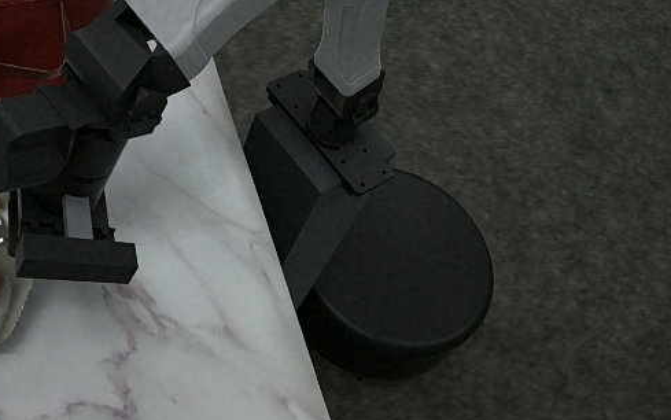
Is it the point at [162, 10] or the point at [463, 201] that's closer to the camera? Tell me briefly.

That would be the point at [162, 10].

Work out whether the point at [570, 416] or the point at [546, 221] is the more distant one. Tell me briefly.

The point at [546, 221], I'd say.

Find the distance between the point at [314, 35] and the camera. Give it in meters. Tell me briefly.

2.17m or so.

